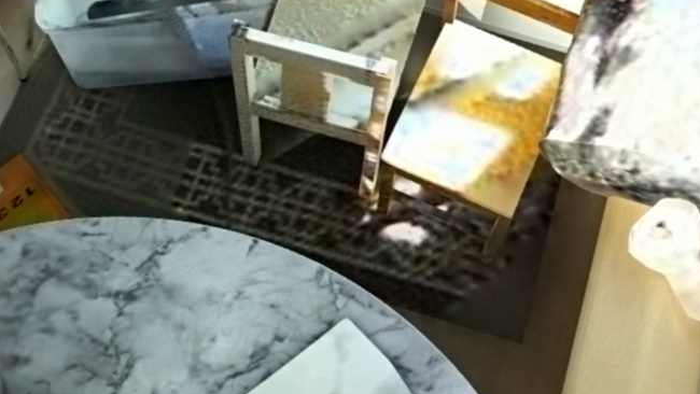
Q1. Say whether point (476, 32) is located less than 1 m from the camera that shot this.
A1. no

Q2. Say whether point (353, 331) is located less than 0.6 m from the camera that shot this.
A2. no

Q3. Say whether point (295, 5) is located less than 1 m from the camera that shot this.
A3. no

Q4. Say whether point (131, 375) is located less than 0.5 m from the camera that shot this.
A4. no

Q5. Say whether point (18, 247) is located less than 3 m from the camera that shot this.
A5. yes

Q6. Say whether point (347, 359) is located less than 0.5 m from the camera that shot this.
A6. no

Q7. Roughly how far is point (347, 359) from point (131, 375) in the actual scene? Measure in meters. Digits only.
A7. 0.25

